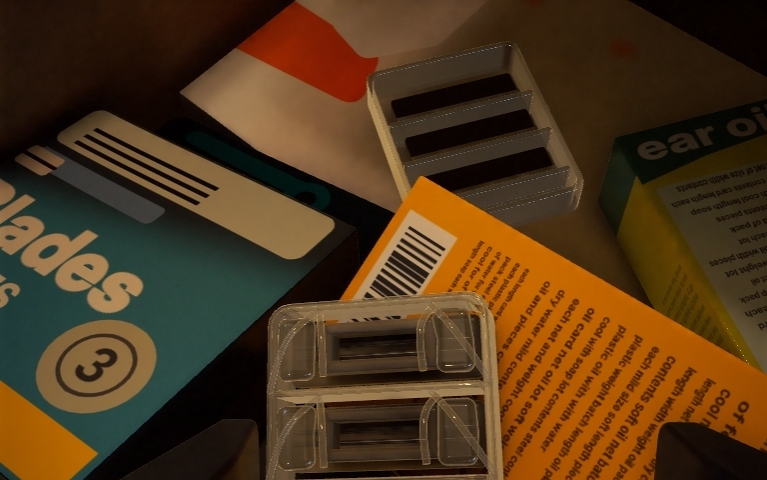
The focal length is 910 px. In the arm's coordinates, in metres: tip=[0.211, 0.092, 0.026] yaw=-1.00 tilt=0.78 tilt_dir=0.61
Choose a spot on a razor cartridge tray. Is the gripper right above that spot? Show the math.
Razor cartridge tray: at (448, 441)
Spot straight below the gripper: below the image
Error right in the image ~ 0.000 m
Error up in the image ~ 0.013 m
Image right, in the arm's axes = (cos(yaw), sin(yaw)) = (cos(-1.00), sin(-1.00)) = (0.540, -0.841)
Image up, in the arm's axes = (-sin(yaw), cos(yaw)) = (0.841, 0.540)
Move = error right * image right + error up * image up = 0.000 * (0.540, -0.841) + 0.013 * (0.841, 0.540) = (0.011, 0.007) m
Target = tip + move = (0.211, 0.092) + (0.011, 0.007) = (0.222, 0.099) m
Distance to move = sqrt(0.011**2 + 0.007**2) = 0.013 m
Lined up (within 0.02 m)? 0.013 < 0.02, so yes
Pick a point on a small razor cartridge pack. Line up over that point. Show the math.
Small razor cartridge pack: at (447, 140)
Spot straight below the gripper: below the image
Error right in the image ~ 0.005 m
Error up in the image ~ 0.107 m
Image right, in the arm's axes = (cos(yaw), sin(yaw)) = (cos(-1.00), sin(-1.00)) = (0.540, -0.841)
Image up, in the arm's axes = (-sin(yaw), cos(yaw)) = (0.841, 0.540)
Move = error right * image right + error up * image up = 0.005 * (0.540, -0.841) + 0.107 * (0.841, 0.540) = (0.093, 0.054) m
Target = tip + move = (0.211, 0.092) + (0.093, 0.054) = (0.304, 0.146) m
Distance to move = sqrt(0.093**2 + 0.054**2) = 0.108 m
Lined up before the move (within 0.02 m)? 0.108 >= 0.02, so no
